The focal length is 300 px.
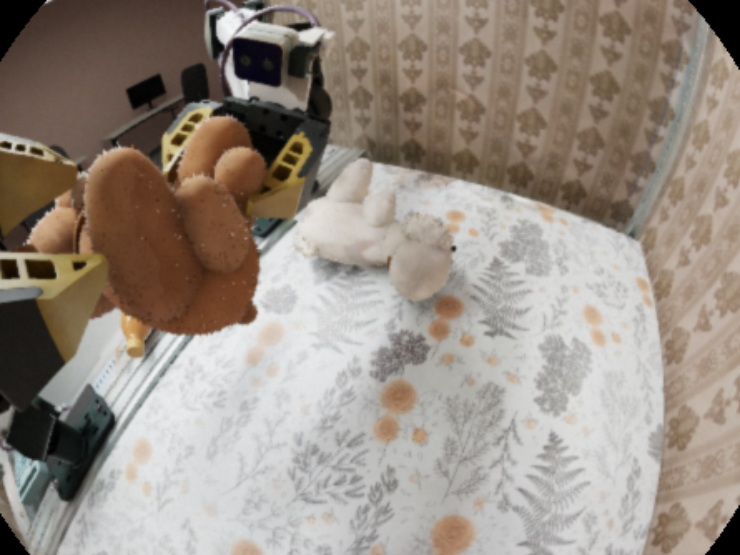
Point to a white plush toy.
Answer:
[318, 235]

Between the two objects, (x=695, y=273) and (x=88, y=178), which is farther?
(x=695, y=273)

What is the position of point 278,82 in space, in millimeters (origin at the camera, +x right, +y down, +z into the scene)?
(-65, -140, 173)

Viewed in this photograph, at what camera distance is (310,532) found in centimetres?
22.2

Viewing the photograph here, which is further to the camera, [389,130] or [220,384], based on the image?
[389,130]

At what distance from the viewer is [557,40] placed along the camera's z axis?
14.42 inches

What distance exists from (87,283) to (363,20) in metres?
0.75

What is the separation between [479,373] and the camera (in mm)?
336

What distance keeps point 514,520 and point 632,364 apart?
0.939 ft

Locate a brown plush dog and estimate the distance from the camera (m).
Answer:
[198,289], 0.153 m

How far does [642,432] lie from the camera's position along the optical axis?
9.34 inches

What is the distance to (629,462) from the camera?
0.714 feet

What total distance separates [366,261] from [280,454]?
281 millimetres

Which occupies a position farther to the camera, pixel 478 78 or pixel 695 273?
pixel 478 78

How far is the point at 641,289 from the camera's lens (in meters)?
0.39

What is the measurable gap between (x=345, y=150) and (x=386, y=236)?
1.615 ft

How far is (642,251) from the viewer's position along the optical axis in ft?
1.55

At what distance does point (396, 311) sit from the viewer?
16.04 inches

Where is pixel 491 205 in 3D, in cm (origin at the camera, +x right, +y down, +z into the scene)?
(24.9, -15.0, 56.5)
